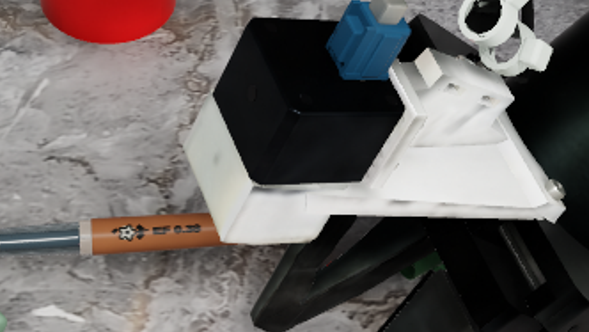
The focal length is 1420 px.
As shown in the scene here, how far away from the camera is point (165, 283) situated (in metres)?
0.456

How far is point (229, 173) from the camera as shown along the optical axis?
324mm

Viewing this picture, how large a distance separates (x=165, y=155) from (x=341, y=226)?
0.102 meters

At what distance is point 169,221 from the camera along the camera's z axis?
0.457 metres

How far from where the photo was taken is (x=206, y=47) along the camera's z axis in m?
0.523

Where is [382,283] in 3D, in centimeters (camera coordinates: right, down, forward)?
(2.9, 3.8, 46.1)

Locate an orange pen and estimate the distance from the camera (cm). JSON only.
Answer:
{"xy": [169, 235], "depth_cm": 45.6}

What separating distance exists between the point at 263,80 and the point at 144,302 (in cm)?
15.9

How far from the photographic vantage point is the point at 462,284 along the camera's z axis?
0.359m

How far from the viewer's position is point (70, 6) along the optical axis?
0.509m

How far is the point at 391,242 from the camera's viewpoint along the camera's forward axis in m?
0.435

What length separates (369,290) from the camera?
459 millimetres

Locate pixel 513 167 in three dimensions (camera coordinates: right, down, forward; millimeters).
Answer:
(55, 1, 354)
